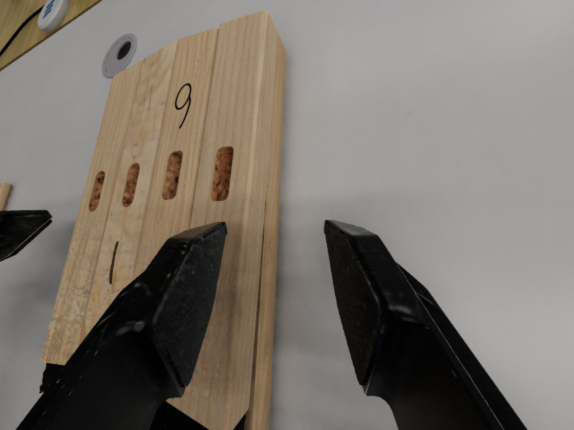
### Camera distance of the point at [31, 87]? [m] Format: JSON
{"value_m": 0.351}

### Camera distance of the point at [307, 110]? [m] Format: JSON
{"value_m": 0.153}

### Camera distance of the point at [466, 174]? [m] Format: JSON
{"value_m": 0.113}

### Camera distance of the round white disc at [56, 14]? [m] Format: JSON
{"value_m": 0.363}

